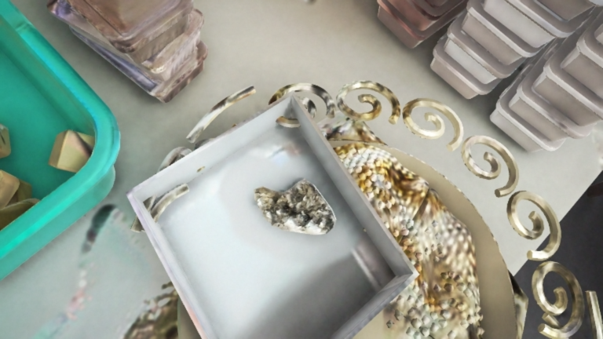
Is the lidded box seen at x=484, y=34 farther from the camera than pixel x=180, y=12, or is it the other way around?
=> The lidded box seen at x=484, y=34.
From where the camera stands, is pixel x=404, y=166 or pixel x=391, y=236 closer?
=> Pixel x=391, y=236.
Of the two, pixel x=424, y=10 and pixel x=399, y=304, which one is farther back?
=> Pixel x=424, y=10.
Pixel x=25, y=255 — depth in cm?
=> About 27.7 centimetres.
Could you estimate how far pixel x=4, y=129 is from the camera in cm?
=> About 30.0 centimetres.
